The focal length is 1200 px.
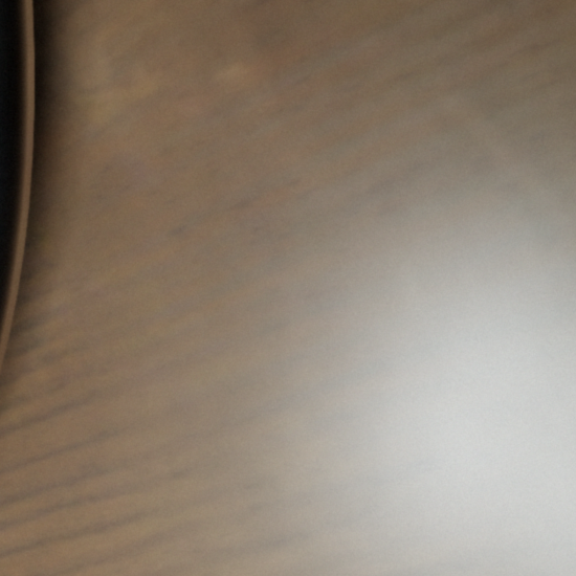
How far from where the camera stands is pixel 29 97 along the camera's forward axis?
6.03 inches

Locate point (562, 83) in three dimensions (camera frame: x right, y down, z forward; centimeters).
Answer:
(3.3, -2.5, 14.6)

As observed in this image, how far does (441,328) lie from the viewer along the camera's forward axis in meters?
0.164

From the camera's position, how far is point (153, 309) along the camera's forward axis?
7.10 inches

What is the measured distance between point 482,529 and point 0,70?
0.093m

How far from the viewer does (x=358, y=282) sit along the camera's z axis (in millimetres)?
166

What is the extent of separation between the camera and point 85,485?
200 mm

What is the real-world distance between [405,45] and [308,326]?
0.043m

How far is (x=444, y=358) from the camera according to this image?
0.544ft

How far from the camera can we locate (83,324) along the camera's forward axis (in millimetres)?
186

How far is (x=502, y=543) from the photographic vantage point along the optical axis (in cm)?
17.4

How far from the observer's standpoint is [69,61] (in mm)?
169

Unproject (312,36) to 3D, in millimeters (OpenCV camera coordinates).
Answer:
(3, -32, 154)

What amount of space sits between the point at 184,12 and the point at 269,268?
37 millimetres

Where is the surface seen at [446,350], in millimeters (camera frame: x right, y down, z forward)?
(22, 9, 165)
